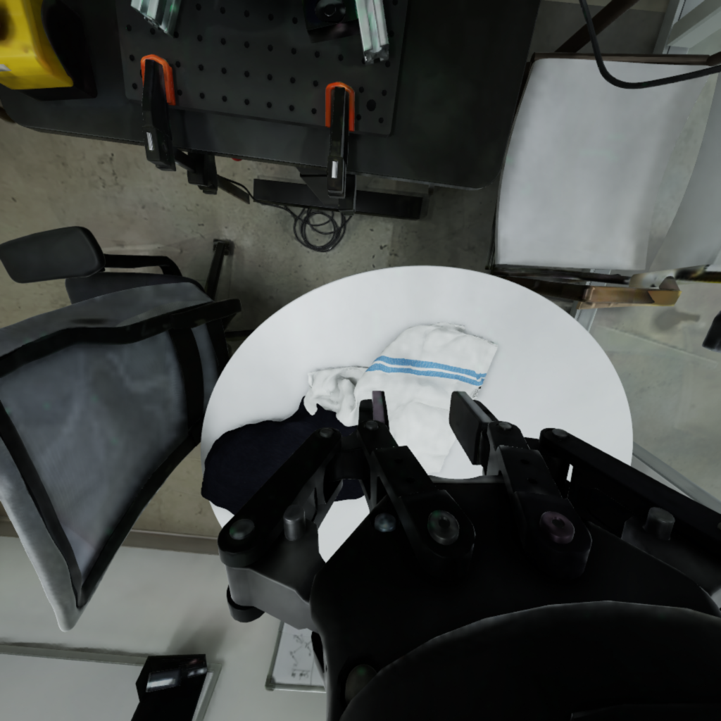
Any idea how far the surface at x=260, y=478 is from the surface at x=261, y=70? [millimeters] Digits only. 581
Any idea how far the surface at x=303, y=165 is from the surface at x=53, y=636? [millimeters] Digits only. 1975
Any idea how far the surface at x=193, y=54 is from the surface at x=239, y=175? [millimeters] Digits only. 874
i need the depth for the surface at x=239, y=175
[millimeters] Digits only. 1083
Please tell me the depth of the surface at x=260, y=478 as seen from the camera. [millimeters] Digits only. 543
nearer the camera? the surface at x=236, y=62 or the surface at x=53, y=636 surface at x=236, y=62
The surface at x=193, y=54 closer than 800 mm to the lens? Write 1 for yes and 0 for no. 1
If I'm looking through this camera, how far away is the surface at x=303, y=165? [millimeters] Digits only. 366
